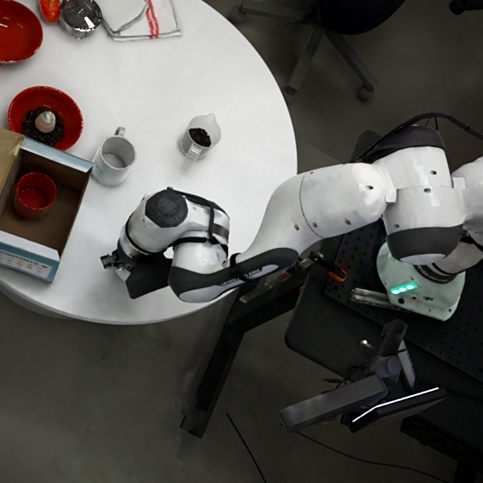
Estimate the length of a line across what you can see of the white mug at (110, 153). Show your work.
Actual span ≈ 8.0 cm
Edges: (99, 146), (131, 166)
Span in the image = √((131 − 99)² + (166 − 146)²) = 38 px
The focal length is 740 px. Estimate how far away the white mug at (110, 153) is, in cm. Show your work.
Distance = focal length × actual span / span in the image = 740 × 8.0 / 38 = 155.8 cm
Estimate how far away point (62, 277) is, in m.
1.590
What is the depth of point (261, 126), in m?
1.892
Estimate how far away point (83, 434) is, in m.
2.216
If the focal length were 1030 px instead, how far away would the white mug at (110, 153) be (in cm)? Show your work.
Distance = focal length × actual span / span in the image = 1030 × 8.0 / 38 = 216.8 cm
